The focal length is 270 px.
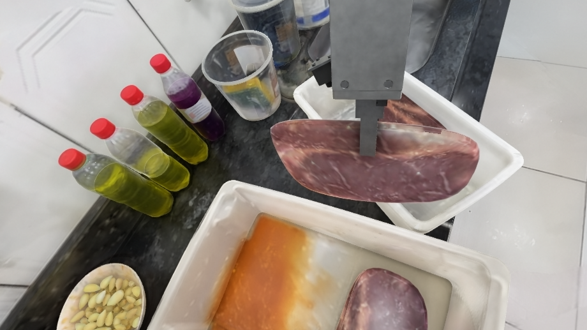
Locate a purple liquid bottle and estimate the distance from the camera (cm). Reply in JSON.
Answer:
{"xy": [192, 110], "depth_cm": 53.5}

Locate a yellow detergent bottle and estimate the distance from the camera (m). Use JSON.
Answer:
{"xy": [124, 186], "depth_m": 0.453}

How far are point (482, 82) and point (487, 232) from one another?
37.76 inches

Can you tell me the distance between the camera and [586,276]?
1086 millimetres

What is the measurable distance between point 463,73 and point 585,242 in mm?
1154

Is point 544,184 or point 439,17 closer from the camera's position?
point 439,17

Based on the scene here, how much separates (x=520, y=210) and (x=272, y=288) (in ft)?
4.37

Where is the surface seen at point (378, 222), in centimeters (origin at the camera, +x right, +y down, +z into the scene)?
(10.9, 7.4, 34.8)

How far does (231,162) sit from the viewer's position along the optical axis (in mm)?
607

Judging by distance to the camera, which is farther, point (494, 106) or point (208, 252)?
point (494, 106)

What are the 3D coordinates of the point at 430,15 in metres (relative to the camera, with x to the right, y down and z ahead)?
(0.453, -0.496, 0.896)

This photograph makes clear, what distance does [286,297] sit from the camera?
443mm

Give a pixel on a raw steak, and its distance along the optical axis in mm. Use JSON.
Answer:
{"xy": [409, 165], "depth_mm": 269}

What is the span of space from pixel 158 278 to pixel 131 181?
20.0 cm

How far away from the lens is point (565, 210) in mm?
1203

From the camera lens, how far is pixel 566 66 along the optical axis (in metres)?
1.51

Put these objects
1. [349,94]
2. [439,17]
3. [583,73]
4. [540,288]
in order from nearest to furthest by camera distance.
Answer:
[349,94], [439,17], [540,288], [583,73]

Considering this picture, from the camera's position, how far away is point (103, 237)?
0.53 m

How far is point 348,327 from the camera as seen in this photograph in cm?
35.4

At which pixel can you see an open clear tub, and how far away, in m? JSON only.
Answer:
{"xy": [251, 90], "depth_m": 0.542}

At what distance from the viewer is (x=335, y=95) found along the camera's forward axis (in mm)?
180
